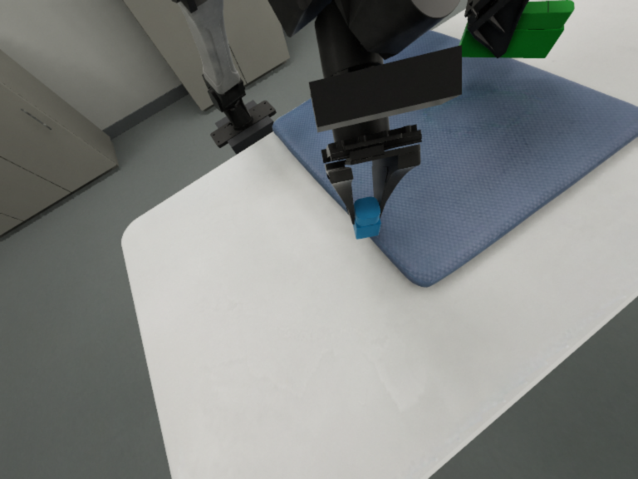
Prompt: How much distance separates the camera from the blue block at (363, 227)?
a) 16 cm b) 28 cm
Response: b

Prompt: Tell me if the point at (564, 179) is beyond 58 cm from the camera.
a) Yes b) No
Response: b

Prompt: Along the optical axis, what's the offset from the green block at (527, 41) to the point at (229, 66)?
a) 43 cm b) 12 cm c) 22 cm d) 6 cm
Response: b

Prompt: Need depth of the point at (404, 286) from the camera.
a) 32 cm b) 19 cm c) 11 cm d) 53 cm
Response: a

